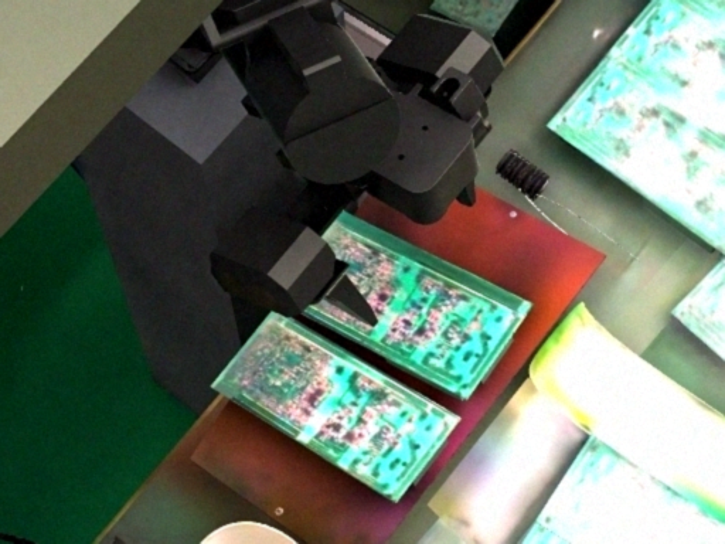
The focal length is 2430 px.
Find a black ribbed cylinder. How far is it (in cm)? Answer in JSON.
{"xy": [527, 172], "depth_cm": 149.9}
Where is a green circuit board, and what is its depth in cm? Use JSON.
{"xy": [279, 383], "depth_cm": 142.2}
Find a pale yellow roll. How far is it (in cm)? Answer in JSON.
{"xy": [594, 395], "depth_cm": 142.8}
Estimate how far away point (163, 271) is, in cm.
184.1
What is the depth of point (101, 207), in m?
1.817
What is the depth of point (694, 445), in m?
1.415
